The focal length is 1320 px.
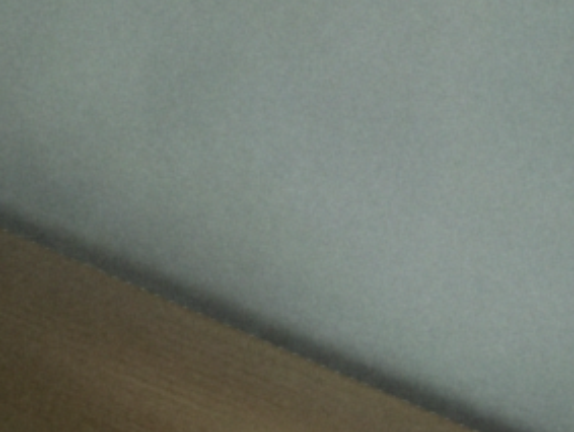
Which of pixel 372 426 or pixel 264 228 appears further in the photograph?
pixel 264 228

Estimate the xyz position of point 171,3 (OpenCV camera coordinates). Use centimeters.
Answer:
(-4.7, -8.7, 54.4)

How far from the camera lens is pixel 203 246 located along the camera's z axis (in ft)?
2.040

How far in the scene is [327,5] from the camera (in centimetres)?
50.4

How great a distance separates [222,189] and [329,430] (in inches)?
4.77

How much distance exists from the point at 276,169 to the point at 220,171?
3.1 cm

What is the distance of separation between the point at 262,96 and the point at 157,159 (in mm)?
77

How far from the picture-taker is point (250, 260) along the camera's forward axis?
61.1cm

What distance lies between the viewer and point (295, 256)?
595 mm

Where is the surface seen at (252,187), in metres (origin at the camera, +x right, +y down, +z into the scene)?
(-0.015, -0.013, 0.583)

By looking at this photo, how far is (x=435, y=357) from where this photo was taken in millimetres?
588

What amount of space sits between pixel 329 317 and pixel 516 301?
0.099m

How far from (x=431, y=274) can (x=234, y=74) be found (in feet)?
0.389

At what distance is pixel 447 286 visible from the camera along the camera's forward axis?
55.9cm

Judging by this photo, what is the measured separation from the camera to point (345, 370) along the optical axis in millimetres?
623

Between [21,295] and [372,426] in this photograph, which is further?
[21,295]

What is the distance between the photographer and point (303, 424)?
544 mm

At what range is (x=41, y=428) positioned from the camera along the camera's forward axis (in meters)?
0.536

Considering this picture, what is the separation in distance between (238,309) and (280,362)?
7.2cm

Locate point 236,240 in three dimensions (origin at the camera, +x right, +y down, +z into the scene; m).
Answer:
(-0.023, 0.011, 0.608)
